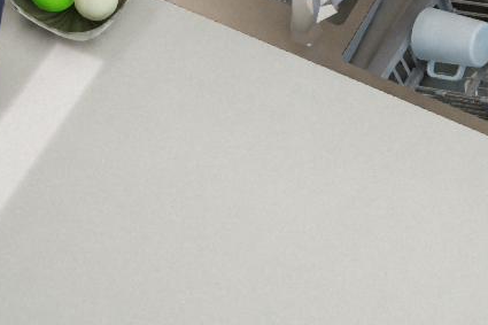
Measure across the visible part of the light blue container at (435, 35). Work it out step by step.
Physical size ≈ 10.8 cm
Opposite edges: (442, 79), (459, 14)
Size in the image = √((459 - 442)² + (79 - 14)²) = 67 px
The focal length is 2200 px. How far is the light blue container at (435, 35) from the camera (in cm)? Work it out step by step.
Distance = focal length × physical size / size in the image = 2200 × 10.8 / 67 = 354.6 cm
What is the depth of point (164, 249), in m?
3.195
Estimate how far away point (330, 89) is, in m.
3.372
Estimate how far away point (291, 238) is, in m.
3.211
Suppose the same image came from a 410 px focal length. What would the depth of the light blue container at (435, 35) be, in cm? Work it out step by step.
Distance = focal length × physical size / size in the image = 410 × 10.8 / 67 = 66.1 cm
